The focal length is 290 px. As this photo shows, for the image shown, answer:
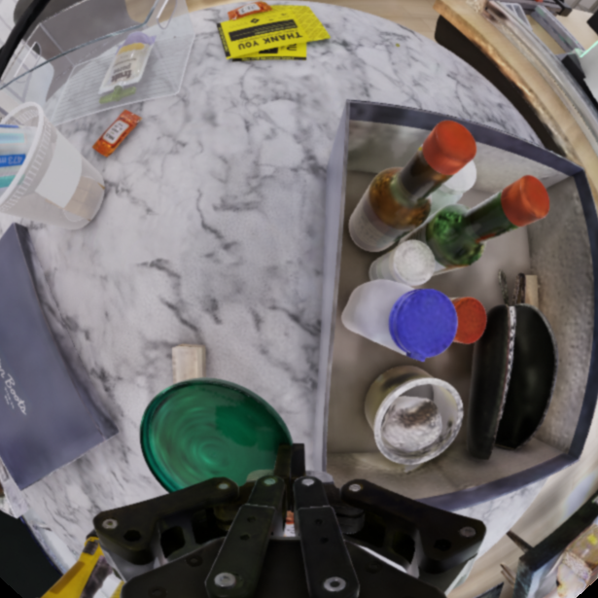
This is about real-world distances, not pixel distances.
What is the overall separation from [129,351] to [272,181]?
24.2 cm

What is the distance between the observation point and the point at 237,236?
0.289m

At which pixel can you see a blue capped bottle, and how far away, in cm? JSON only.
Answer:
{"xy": [364, 312], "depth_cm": 18.7}

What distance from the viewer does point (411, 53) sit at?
30.2 cm

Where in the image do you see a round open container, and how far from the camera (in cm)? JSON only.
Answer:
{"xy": [419, 412], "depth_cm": 23.8}

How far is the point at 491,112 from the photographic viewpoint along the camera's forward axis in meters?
0.301

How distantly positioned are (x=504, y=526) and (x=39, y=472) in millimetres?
677

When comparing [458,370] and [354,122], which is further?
[458,370]

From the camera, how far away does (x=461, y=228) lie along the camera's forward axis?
0.576 ft

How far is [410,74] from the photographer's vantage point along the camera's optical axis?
0.984ft

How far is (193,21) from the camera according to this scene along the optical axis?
0.982 feet

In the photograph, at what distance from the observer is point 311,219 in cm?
29.1

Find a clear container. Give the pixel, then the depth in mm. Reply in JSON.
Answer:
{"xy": [119, 45], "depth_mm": 185}

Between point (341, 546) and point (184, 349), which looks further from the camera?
point (184, 349)

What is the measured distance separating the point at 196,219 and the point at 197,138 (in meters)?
0.102

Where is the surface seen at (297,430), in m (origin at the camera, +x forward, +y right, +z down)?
(0.284, -0.002, 0.135)

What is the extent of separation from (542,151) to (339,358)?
28.5cm

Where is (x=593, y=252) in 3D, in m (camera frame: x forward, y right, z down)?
(0.192, 0.304, -0.038)

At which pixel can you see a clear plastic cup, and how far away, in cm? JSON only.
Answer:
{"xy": [52, 197], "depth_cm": 20.3}

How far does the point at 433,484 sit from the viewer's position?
0.683 ft

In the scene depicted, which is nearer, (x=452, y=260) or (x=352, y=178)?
(x=452, y=260)

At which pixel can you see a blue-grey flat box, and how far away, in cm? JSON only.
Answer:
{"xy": [29, 399], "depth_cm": 25.2}
